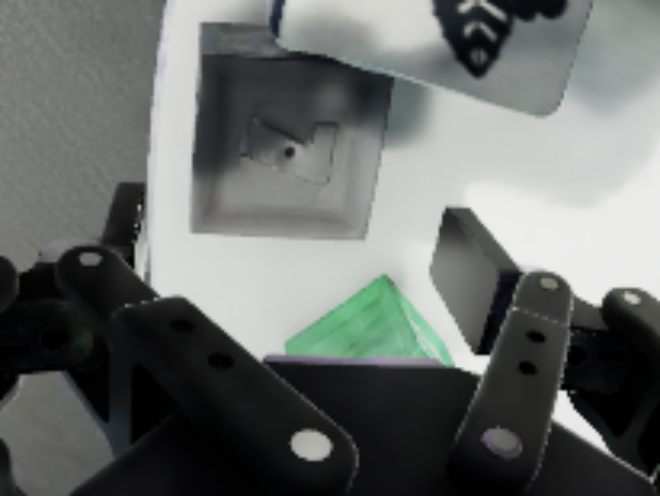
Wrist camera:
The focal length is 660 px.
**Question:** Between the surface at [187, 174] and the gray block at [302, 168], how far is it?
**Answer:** ~6.6 centimetres

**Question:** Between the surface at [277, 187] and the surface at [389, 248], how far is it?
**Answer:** ~8.9 centimetres

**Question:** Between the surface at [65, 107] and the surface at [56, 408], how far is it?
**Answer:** ~63.0 centimetres

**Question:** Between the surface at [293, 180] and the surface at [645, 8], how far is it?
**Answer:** ~17.0 centimetres

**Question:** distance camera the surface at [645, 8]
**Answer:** ~24.1 centimetres

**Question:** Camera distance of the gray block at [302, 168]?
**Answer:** ~18.9 centimetres

